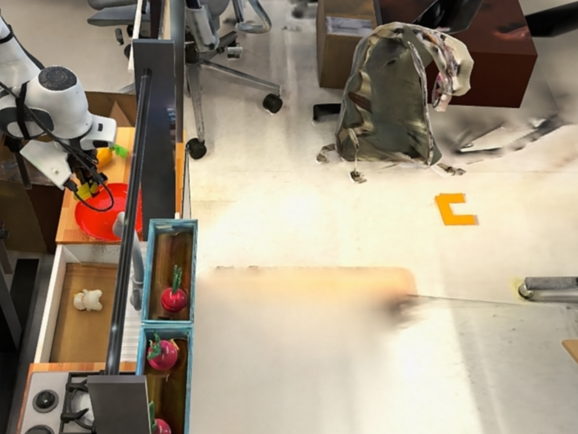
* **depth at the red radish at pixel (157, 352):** 4.6 feet
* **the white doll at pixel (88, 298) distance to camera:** 5.8 feet
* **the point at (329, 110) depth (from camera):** 9.9 feet
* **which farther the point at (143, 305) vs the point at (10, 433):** the point at (10, 433)
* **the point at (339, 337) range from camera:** 7.8 feet
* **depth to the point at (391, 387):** 7.4 feet
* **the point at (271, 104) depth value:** 9.9 feet
